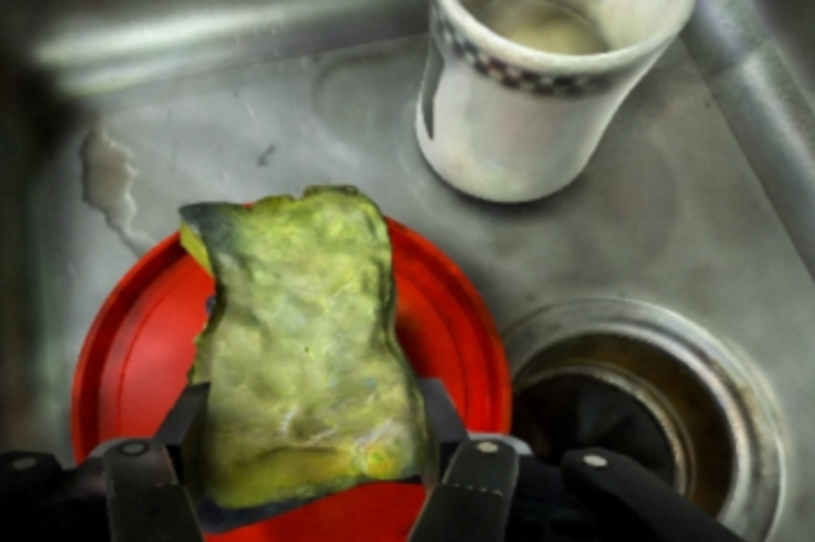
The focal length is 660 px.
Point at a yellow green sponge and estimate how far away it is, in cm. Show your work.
Pixel: (276, 420)
Edge pixels: (190, 366), (402, 349)
Span in pixels = √((402 - 190)² + (366 - 349)²) = 213 px
Real span ≈ 5.4 cm
Distance from the camera = focal length × real span / span in pixels = 660 × 5.4 / 213 = 16.7 cm
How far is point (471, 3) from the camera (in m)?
0.257
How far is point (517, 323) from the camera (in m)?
0.264
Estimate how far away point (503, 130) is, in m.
0.233
